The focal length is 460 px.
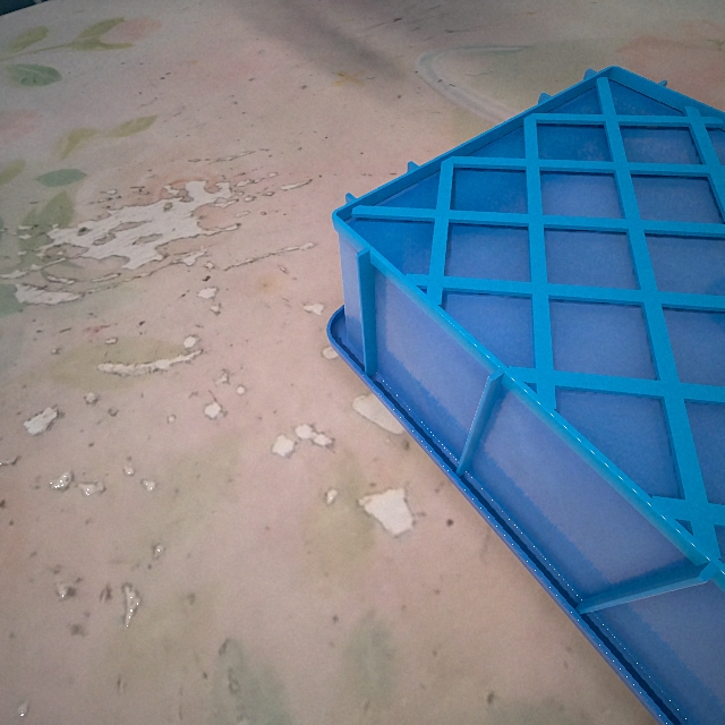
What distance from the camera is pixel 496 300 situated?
0.11 metres

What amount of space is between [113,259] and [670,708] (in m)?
0.25

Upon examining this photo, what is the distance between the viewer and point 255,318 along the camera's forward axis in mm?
187

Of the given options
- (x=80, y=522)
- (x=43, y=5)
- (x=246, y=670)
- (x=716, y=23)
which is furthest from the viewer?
(x=43, y=5)

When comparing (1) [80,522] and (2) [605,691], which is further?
(1) [80,522]

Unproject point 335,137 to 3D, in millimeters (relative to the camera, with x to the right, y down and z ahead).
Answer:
(-15, -124, 253)

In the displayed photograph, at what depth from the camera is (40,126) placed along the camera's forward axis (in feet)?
0.92

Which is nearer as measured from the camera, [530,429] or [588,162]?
[530,429]

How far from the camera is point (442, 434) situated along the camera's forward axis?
14.7 centimetres

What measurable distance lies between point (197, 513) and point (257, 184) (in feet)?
0.54

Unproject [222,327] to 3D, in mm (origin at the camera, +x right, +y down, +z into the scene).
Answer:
(-57, -14, 186)

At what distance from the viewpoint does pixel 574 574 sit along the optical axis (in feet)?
0.40

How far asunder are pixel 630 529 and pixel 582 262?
0.208 ft

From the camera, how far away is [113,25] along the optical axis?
35.3 cm

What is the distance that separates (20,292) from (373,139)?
7.37 inches

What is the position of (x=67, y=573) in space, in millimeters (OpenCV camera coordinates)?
(-89, 64, 139)

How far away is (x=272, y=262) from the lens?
0.20 metres

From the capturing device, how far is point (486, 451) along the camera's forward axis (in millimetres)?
126

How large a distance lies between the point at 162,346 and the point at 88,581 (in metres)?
0.09

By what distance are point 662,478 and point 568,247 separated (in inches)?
2.41

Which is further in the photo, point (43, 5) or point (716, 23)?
point (43, 5)

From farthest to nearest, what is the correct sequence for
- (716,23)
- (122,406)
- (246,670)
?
(716,23), (122,406), (246,670)

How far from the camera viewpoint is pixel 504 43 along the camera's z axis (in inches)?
11.67
